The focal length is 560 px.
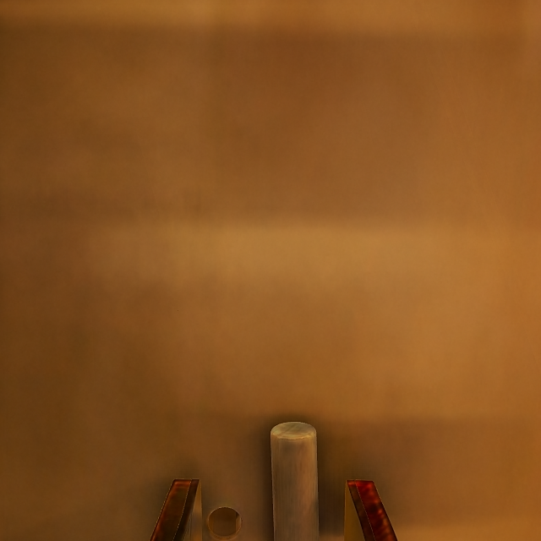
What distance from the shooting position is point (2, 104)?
13.0cm

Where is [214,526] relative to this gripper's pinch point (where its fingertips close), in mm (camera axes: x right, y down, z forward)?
(-16, 7, 8)

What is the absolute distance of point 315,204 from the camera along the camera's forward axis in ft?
0.45

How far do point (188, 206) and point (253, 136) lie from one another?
0.02 metres

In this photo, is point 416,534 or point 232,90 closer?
point 232,90

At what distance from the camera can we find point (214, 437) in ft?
0.48

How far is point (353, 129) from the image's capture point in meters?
0.14

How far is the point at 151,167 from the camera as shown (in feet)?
0.44

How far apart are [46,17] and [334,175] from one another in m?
0.08

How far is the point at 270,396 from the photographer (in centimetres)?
14.5

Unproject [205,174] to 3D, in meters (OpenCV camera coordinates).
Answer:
(-0.016, -0.023, 0.135)

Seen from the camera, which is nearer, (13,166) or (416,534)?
(13,166)

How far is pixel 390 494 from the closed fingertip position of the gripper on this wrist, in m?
0.03

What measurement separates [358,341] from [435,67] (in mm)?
70

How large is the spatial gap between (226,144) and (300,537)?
98 mm

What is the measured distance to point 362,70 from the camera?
0.13 m

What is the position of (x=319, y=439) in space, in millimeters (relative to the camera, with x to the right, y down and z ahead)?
(13, 45, 148)

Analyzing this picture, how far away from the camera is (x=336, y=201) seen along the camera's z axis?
138 millimetres

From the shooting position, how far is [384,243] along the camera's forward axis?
14.0 centimetres

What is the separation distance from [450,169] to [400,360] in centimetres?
5.0

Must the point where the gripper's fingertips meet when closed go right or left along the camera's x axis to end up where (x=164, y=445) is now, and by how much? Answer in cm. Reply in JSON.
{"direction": "left", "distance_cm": 2.8}

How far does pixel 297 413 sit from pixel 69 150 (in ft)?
0.28

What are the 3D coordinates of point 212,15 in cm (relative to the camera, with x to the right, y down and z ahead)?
(-1.3, -5.9, 13.0)
